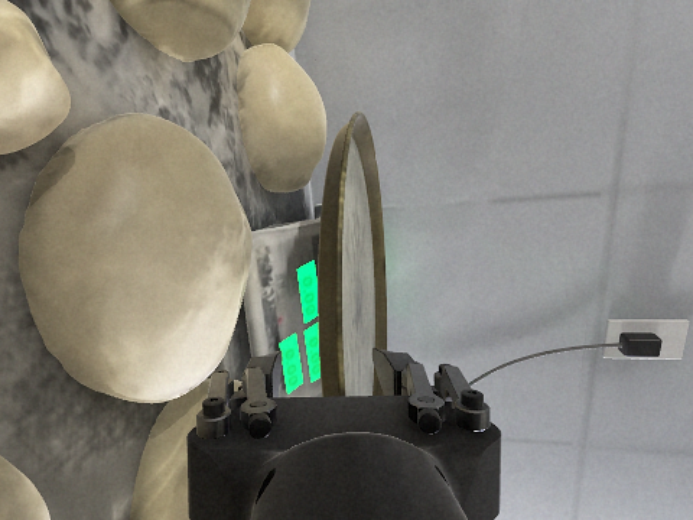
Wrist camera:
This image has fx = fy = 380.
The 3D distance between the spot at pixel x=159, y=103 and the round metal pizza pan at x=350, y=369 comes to 0.287 m.
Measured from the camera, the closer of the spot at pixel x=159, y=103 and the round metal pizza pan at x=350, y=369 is the spot at pixel x=159, y=103.
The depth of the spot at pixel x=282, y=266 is 0.388 m.
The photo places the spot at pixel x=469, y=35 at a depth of 0.590 m.
